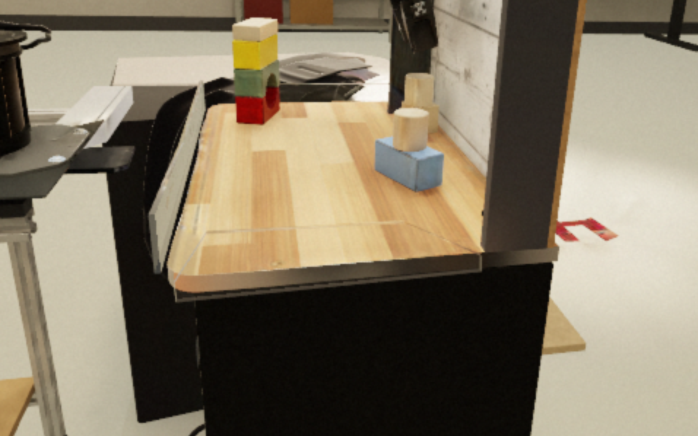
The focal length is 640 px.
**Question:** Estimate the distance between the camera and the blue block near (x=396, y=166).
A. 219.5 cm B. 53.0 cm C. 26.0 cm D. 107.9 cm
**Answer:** B. 53.0 cm

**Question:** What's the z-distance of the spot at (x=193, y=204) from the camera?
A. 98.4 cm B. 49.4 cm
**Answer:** B. 49.4 cm

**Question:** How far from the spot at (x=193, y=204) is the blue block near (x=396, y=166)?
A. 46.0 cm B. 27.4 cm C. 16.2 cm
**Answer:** C. 16.2 cm

